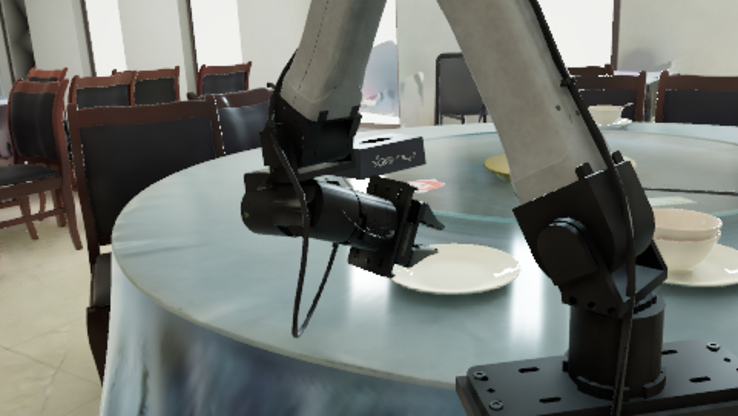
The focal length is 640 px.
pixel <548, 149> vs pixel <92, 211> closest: Pixel <548, 149>.
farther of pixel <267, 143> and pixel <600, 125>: Pixel <600, 125>.
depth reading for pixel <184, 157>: 209 centimetres.
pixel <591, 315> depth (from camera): 42 centimetres.
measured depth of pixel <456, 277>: 86 centimetres.
